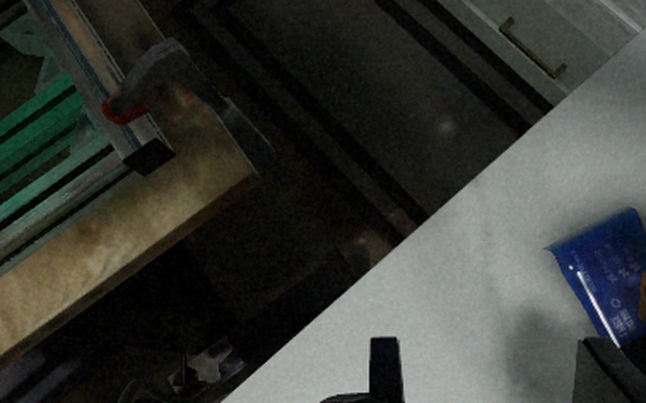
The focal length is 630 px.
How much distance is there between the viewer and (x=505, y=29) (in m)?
1.093

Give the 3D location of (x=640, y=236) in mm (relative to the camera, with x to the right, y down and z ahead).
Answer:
(161, 17, 303)

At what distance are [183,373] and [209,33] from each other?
0.824m

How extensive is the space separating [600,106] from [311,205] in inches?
41.20

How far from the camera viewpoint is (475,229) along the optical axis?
13.38 inches

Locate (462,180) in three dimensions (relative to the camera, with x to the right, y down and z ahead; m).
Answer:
(0.293, -0.043, 1.298)

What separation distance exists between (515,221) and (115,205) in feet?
1.394

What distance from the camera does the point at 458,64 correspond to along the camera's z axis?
1384 mm

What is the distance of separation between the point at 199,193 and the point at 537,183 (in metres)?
0.363

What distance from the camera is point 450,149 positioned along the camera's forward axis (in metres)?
1.327

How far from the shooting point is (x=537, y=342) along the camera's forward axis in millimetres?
312

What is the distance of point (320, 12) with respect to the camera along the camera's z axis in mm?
1515

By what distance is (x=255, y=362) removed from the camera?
1294mm

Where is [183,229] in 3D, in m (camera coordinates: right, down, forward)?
(-0.131, 0.029, 0.622)

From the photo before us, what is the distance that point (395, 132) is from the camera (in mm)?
1372

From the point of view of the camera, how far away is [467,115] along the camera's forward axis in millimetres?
1341
